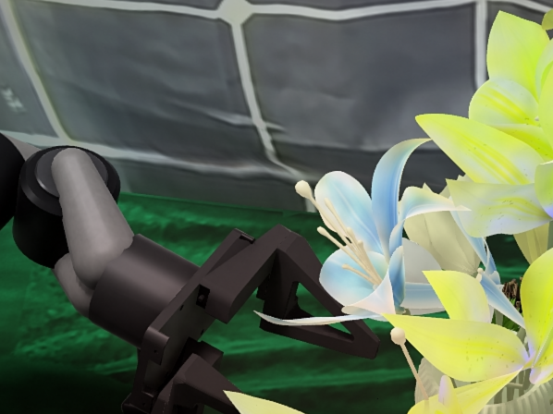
<question>please estimate depth for the blue lily at x=343, y=200
Use feet.</question>
<answer>approximately 3.9 feet</answer>
<question>Guess how far the surface at x=412, y=281 is from the lens. Use feet.</question>
<answer>approximately 4.0 feet</answer>
<question>Give the depth of the surface at x=58, y=199 relative to the camera. Use feet.</question>
<answer>approximately 4.3 feet</answer>
<question>Measure the straight-line distance from the surface at x=115, y=369 to the blue lily at x=343, y=200. Use feet.</question>
<answer>approximately 1.1 feet</answer>
<question>Find the distance between the surface at x=504, y=177 and the camera. Use feet.</question>
<answer>approximately 3.8 feet</answer>
<question>Give an estimate of the distance between the surface at x=58, y=199 and the surface at x=412, y=281. Use feet.</question>
<answer>approximately 0.7 feet</answer>
<question>How far from the camera would you say the surface at x=300, y=239 is in feet?</question>
<answer>approximately 4.3 feet</answer>
